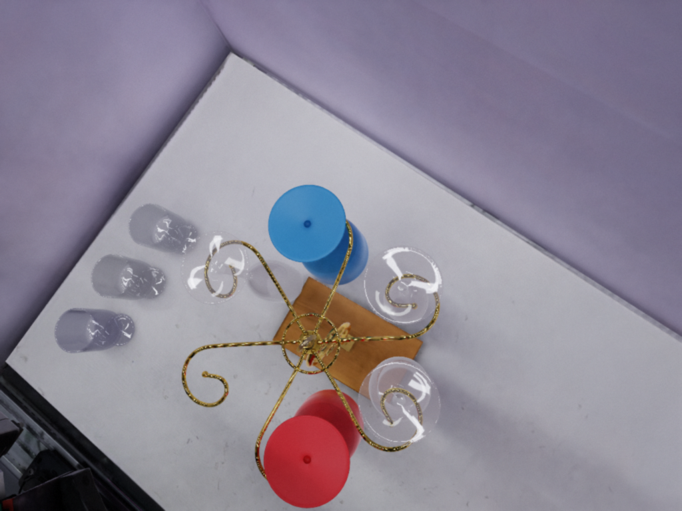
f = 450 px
- Who's closer to the camera, the clear wine glass at x=403, y=296 or the wine glass rack at x=343, y=327?
= clear wine glass
- Tell me the distance between the camera and the spot at x=563, y=317. In centimeters, please. Leave out the unit.
= 70.9
- the depth at the spot at x=83, y=241 in centimeters? Leave out the unit.
= 85.0
- What is the true 3D distance from the red wine glass at x=324, y=434 to the clear wine glass at x=403, y=296 in centimeters? Leave out the unit.
= 14.0
